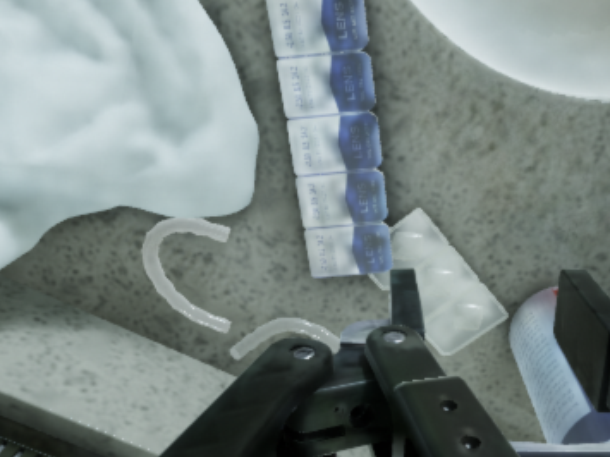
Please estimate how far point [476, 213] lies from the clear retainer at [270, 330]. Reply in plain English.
13.5 cm
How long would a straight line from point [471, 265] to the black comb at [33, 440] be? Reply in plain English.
Best guess: 23.4 cm.
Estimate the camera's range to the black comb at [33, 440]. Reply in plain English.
Somewhere near 28.6 cm.
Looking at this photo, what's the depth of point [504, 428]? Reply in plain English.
Looks like 35.6 cm.
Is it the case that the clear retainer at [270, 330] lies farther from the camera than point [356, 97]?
Yes
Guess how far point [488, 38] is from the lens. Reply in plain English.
Somewhere near 34.2 cm.
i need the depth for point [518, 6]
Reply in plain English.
Roughly 36.2 cm from the viewpoint.
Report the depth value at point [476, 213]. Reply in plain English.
About 30.8 cm.
